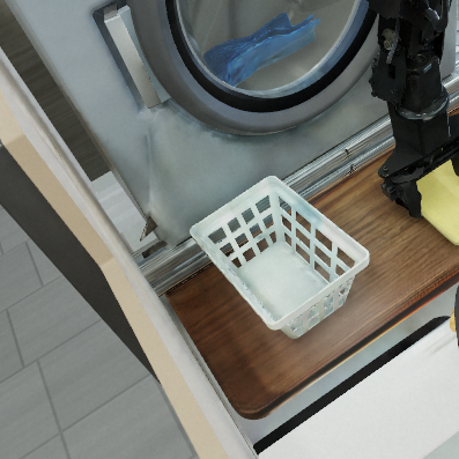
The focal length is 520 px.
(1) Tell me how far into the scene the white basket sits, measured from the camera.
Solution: Around 0.485m.
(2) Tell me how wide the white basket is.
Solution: Best guess: 0.102m.
